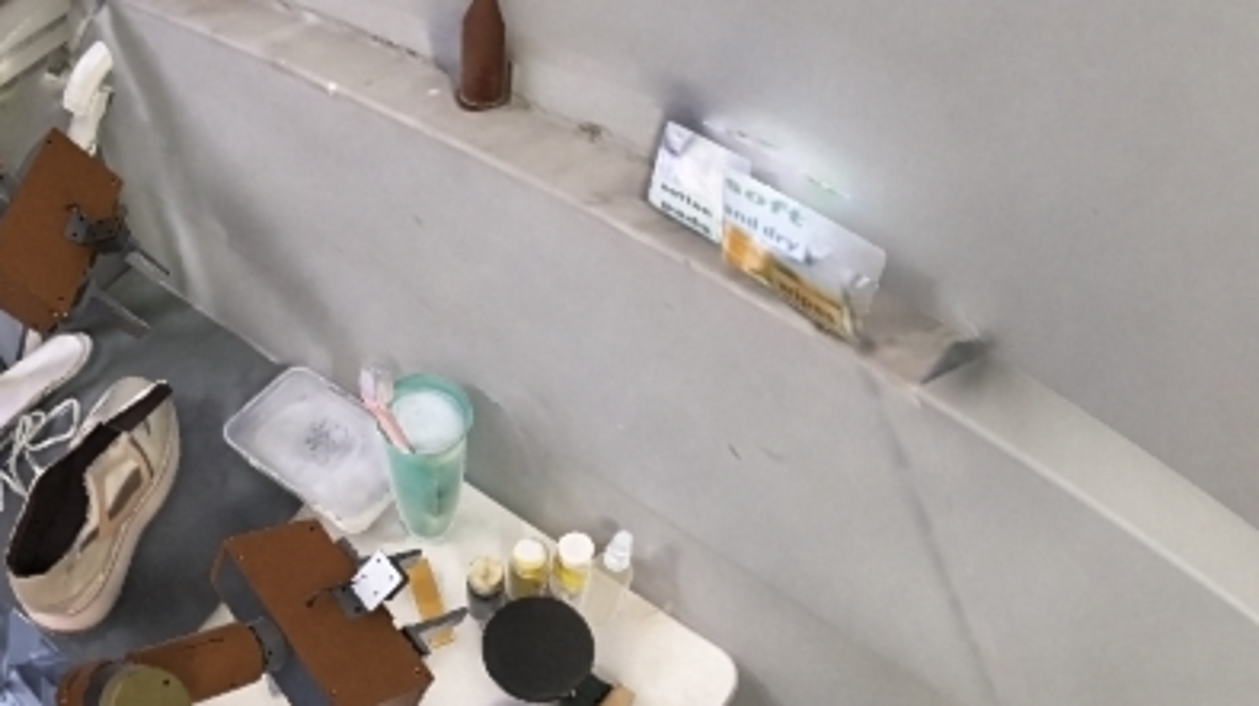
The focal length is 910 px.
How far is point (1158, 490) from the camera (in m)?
0.435
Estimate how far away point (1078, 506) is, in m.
0.437
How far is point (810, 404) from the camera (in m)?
0.524
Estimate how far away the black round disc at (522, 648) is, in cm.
78.0
